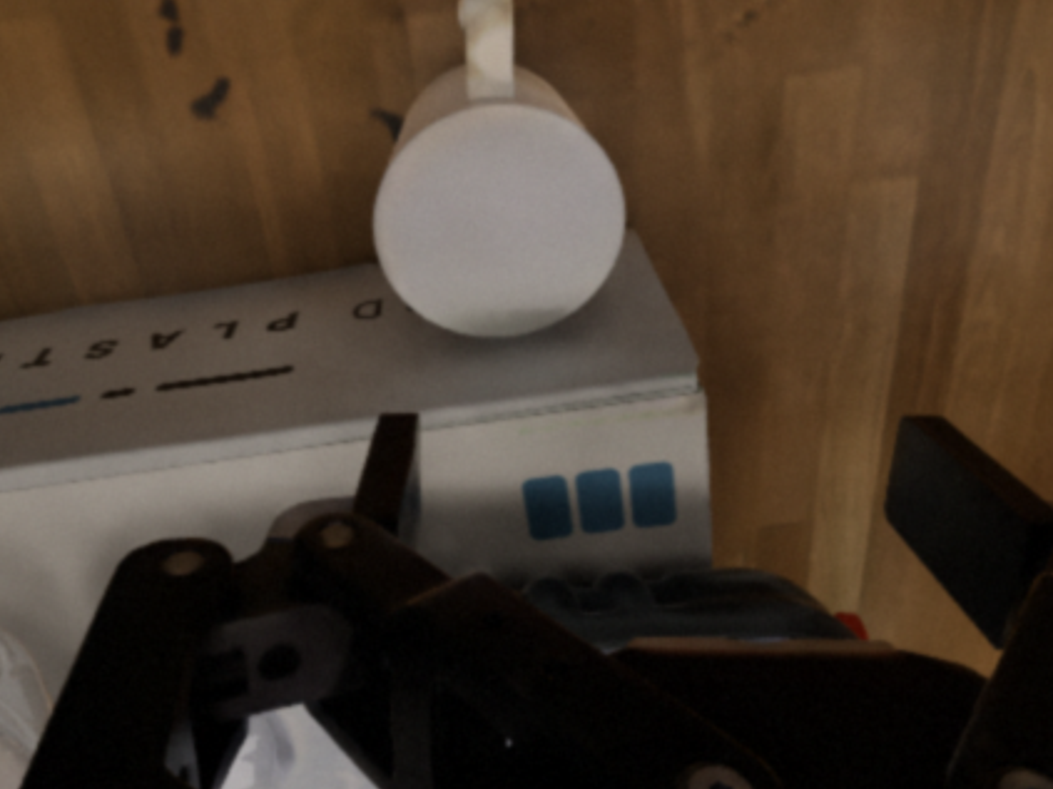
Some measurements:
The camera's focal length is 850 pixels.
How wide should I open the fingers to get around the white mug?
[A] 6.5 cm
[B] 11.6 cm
A
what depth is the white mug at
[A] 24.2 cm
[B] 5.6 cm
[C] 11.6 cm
A
